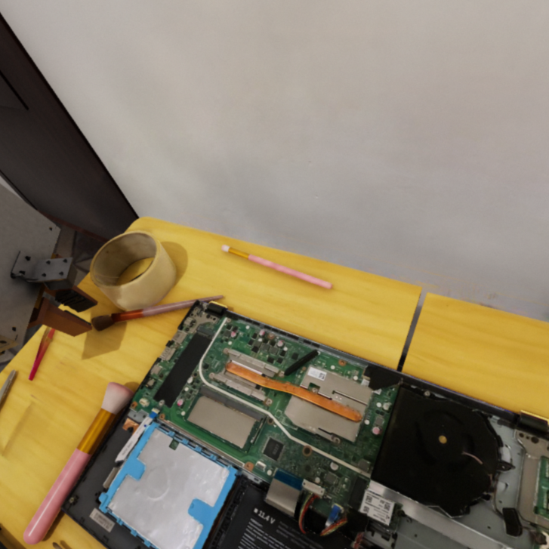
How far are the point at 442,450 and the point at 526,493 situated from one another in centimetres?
5.5

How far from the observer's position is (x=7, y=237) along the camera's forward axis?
34.2cm

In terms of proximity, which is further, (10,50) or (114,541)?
(10,50)

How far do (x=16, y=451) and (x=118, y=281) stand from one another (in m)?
0.21

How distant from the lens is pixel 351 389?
1.042 ft

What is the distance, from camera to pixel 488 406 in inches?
11.31

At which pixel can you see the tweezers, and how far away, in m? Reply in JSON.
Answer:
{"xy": [41, 354], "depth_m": 0.432}

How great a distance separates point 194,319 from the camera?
405mm

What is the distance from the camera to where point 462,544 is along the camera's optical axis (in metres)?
0.25

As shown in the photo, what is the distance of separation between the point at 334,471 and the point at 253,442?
7.0 cm

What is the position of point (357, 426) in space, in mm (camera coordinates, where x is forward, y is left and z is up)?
(299, -68, -124)

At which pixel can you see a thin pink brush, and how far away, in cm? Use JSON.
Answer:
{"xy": [315, 279], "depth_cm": 40.6}

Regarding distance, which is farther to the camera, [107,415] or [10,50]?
[10,50]

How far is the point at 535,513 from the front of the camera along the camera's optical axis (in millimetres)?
245

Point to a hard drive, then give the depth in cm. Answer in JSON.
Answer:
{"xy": [171, 474], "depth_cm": 30.9}

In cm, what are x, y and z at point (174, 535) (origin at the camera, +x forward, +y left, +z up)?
(28.3, 7.7, -20.1)

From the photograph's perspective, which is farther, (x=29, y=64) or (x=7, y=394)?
(x=29, y=64)

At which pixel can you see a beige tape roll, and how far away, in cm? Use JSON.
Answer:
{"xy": [165, 271], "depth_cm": 43.7}

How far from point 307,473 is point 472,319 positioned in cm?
20.6

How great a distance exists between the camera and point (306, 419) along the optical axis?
1.023 feet

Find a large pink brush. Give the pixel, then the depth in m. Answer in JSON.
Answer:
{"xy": [78, 463], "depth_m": 0.331}

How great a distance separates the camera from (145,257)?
1.621 ft
